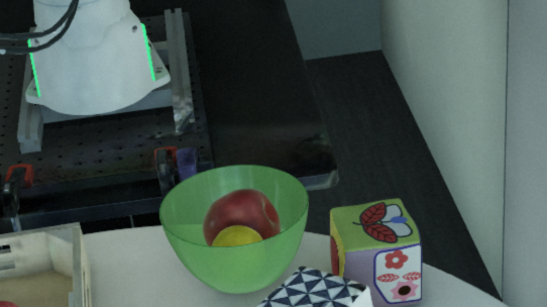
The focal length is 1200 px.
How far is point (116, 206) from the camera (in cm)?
144.4
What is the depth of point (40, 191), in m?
1.466
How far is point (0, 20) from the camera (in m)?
1.897
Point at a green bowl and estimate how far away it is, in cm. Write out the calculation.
Location: (234, 268)
Opposite edges: (163, 229), (304, 229)
Size in the image = 304 - 163 = 141 px
Physical size ≈ 15.0 cm
Distance = focal length · physical size / size in the image = 1200 · 15.0 / 141 = 127.7 cm
